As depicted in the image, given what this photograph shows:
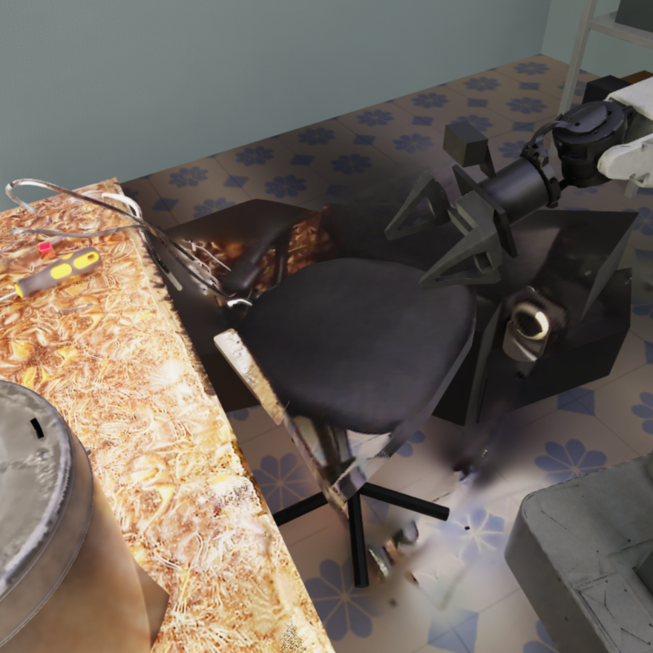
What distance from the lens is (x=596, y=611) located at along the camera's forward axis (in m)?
1.011

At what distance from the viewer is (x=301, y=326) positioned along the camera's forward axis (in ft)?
3.754

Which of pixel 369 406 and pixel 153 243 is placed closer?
pixel 369 406

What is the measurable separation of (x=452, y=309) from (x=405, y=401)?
9.34 inches

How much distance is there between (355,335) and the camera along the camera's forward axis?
109.9 cm

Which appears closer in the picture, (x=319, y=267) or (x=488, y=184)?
(x=488, y=184)

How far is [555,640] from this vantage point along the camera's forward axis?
1137 millimetres

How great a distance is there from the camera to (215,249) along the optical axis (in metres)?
1.568

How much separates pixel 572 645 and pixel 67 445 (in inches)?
43.87

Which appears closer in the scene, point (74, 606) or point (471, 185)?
point (74, 606)

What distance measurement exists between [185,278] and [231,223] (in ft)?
0.836

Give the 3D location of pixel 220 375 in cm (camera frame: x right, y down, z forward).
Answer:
(-23.7, 11.0, 129.4)

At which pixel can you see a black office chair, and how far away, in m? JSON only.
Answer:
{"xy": [360, 316], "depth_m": 1.140}

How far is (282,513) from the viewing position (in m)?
1.393

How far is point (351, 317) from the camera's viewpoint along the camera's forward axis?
114.3cm

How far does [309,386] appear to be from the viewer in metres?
1.015

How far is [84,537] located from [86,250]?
1.644 feet

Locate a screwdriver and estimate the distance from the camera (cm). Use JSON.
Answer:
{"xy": [48, 277], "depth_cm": 68.0}

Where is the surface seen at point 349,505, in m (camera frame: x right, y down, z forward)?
(0.053, 0.422, 1.381)
